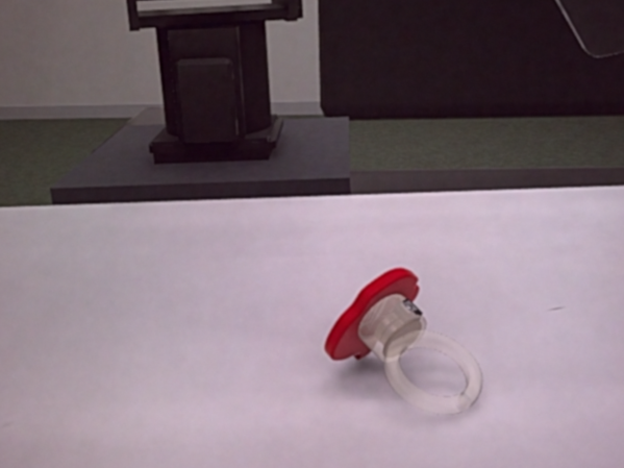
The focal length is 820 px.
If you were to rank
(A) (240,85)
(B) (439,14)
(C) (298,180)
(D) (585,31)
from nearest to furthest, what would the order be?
(D) (585,31) < (C) (298,180) < (A) (240,85) < (B) (439,14)

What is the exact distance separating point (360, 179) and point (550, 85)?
28.6 cm

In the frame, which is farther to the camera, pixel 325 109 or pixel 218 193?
pixel 325 109

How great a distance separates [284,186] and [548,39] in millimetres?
781

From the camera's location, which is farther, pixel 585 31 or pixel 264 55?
pixel 264 55

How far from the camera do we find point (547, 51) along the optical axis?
106.0cm

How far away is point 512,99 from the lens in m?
1.08

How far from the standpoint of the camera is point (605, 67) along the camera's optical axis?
106.4 centimetres

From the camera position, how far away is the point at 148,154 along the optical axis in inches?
17.23

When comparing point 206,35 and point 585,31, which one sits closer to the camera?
point 585,31

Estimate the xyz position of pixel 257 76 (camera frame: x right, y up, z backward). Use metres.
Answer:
(-0.028, 0.080, -0.417)

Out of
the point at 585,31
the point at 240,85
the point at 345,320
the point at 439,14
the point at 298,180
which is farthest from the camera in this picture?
the point at 439,14

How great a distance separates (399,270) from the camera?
192 millimetres

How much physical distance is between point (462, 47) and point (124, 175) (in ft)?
2.47

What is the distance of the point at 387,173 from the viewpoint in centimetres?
105.1

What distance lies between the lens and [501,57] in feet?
3.49

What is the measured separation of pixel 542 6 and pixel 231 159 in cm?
75.3

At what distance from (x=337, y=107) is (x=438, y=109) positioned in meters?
0.14

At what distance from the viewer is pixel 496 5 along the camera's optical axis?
1043mm

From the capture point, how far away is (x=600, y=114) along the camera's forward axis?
1.09m

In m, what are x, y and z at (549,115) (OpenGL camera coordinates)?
(0.318, 0.159, -1.094)

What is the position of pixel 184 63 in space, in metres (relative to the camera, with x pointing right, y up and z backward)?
(-0.061, 0.082, -0.395)
